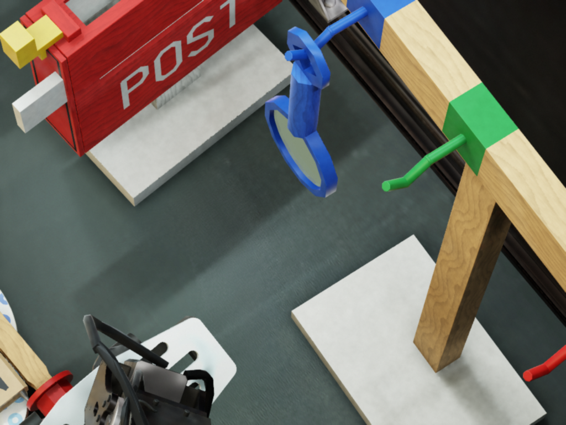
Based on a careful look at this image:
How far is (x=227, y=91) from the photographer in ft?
4.01

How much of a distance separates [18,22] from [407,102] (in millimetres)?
315

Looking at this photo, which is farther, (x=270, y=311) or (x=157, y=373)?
(x=270, y=311)

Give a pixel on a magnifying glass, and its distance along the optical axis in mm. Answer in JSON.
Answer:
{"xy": [301, 136], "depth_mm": 964}

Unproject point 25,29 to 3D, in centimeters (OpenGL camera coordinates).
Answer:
(-15.0, 10.7, -102.3)

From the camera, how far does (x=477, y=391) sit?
3.758 ft

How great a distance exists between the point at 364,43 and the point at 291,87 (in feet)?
1.06

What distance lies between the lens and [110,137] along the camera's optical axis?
3.955ft

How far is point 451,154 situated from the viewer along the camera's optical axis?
1.21 metres

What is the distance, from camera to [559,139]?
1.08 m

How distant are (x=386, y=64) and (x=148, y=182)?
0.19m

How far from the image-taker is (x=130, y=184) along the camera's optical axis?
119.3 cm

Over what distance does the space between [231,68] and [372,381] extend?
24.6 cm

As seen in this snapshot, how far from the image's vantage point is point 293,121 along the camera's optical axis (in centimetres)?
95.0

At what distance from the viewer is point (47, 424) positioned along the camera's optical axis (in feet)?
3.20

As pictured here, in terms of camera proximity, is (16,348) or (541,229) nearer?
(541,229)

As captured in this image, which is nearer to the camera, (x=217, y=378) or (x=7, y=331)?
(x=217, y=378)

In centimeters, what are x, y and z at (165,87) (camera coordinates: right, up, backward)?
(-7.9, 8.4, -118.1)

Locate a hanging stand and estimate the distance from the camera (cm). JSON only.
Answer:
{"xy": [378, 333], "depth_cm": 115.9}
